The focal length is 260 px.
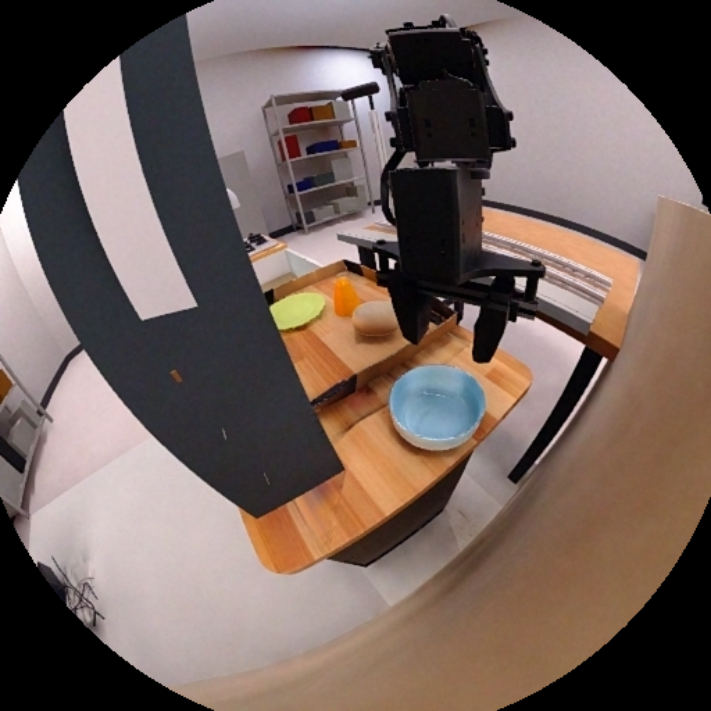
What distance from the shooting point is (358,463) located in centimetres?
19.0

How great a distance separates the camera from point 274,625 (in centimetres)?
38.6

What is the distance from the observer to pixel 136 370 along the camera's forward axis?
8.2 centimetres

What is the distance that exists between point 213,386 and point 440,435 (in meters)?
0.162

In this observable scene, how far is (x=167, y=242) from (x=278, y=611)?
78.0 cm

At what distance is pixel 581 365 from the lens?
0.302 meters

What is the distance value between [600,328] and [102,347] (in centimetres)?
46.7

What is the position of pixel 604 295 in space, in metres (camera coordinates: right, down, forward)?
(0.382, -0.093, 0.267)

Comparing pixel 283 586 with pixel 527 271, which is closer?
pixel 527 271

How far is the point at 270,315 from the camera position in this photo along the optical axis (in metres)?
0.107

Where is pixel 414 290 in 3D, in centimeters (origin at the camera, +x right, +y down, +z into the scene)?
(3.4, -3.7, 14.7)

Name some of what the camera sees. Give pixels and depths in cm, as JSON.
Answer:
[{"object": "blue bowl", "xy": [443, 424], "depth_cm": 19.7}, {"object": "green plate", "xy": [300, 303], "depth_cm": 39.3}, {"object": "cardboard fence", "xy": [370, 372], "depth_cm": 24.0}, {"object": "beige potato", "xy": [375, 314], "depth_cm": 27.4}]

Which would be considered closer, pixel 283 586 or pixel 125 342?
pixel 125 342

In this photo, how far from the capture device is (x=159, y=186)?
0.060m

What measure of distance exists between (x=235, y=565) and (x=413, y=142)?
0.881m

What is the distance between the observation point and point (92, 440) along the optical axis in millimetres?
943

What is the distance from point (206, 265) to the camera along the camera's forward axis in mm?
84

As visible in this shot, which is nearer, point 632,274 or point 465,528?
point 632,274
